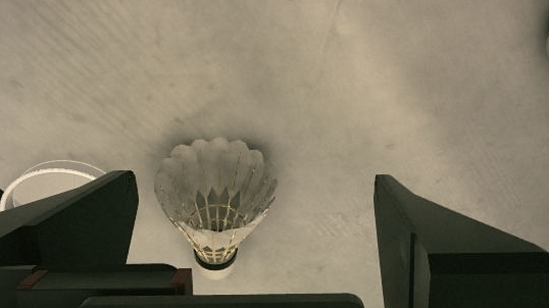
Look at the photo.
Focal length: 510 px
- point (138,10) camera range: 247 mm.
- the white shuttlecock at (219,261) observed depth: 307 mm.
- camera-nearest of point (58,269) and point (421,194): Point (58,269).
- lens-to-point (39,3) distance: 242 mm.
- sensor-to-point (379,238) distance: 171 mm.
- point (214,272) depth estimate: 310 mm.
